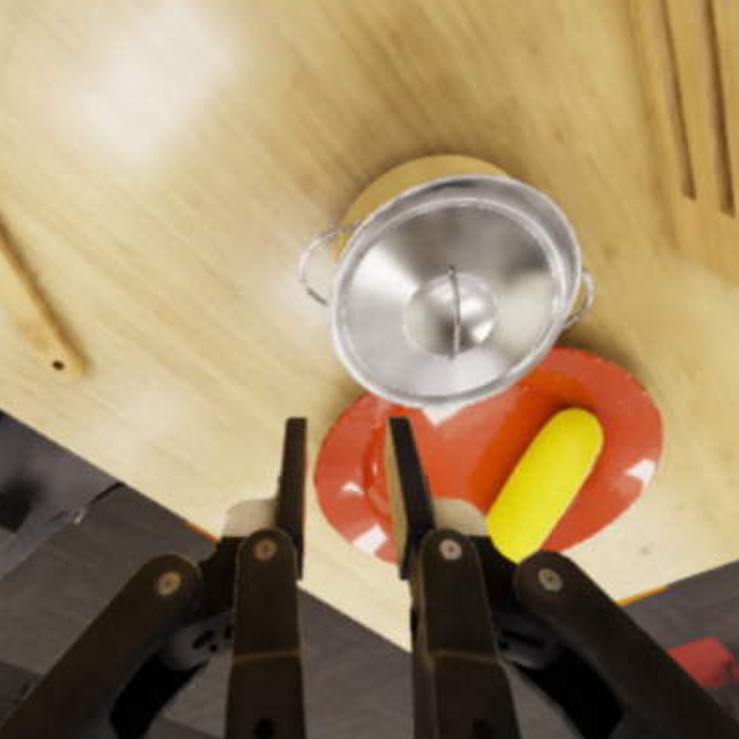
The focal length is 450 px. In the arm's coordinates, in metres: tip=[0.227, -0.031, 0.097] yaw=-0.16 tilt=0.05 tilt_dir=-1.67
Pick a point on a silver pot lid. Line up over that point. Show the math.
Silver pot lid: pixel (448, 307)
Spot straight below the gripper: (338, 293)
Offset right in the image ≈ 0.055 m
Offset up in the image ≈ -0.008 m
Image right, in the arm's axes = (cos(yaw), sin(yaw)) = (cos(-0.16), sin(-0.16)) = (0.987, -0.159)
Image up, in the arm's axes = (-sin(yaw), cos(yaw)) = (0.159, 0.987)
Move = offset right * image right + offset up * image up = 0.055 * (0.987, -0.159) + (-0.008) * (0.159, 0.987) = (0.053, -0.017) m
Goal = tip + move = (0.227, -0.031) + (0.053, -0.017) = (0.280, -0.048) m
Length of the move = sqrt(0.053^2 + (-0.017)^2) = 0.056 m
Lined up already (within 0.02 m)? 0.056 >= 0.02, so no
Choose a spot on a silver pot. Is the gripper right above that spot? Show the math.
Silver pot: pixel (439, 169)
Spot straight below the gripper: (338, 293)
Offset right in the image ≈ 0.047 m
Offset up in the image ≈ 0.054 m
Image right, in the arm's axes = (cos(yaw), sin(yaw)) = (cos(-0.16), sin(-0.16)) = (0.987, -0.159)
Image up, in the arm's axes = (-sin(yaw), cos(yaw)) = (0.159, 0.987)
Move = offset right * image right + offset up * image up = 0.047 * (0.987, -0.159) + 0.054 * (0.159, 0.987) = (0.055, 0.046) m
Goal = tip + move = (0.227, -0.031) + (0.055, 0.046) = (0.282, 0.015) m
Length of the move = sqrt(0.055^2 + 0.046^2) = 0.072 m
Lined up (within 0.02 m)? 0.072 >= 0.02, so no
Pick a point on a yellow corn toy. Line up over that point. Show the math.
Yellow corn toy: pixel (541, 490)
Spot straight below the gripper: (338, 293)
Offset right in the image ≈ 0.150 m
Offset up in the image ≈ -0.172 m
Image right, in the arm's axes = (cos(yaw), sin(yaw)) = (cos(-0.16), sin(-0.16)) = (0.987, -0.159)
Image up, in the arm's axes = (-sin(yaw), cos(yaw)) = (0.159, 0.987)
Move = offset right * image right + offset up * image up = 0.150 * (0.987, -0.159) + (-0.172) * (0.159, 0.987) = (0.121, -0.194) m
Goal = tip + move = (0.227, -0.031) + (0.121, -0.194) = (0.348, -0.225) m
Length of the move = sqrt(0.121^2 + (-0.194)^2) = 0.229 m
Lined up already (within 0.02 m)? 0.229 >= 0.02, so no
